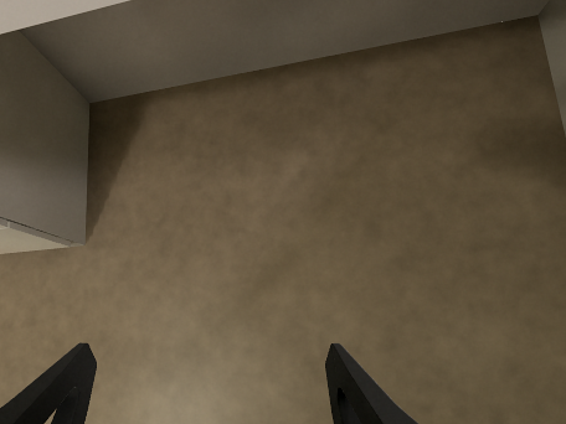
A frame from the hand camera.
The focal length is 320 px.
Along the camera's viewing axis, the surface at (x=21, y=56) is 81.3 cm out.
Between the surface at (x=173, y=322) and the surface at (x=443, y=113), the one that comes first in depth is the surface at (x=173, y=322).
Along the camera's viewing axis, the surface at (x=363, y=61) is 107.3 cm out.
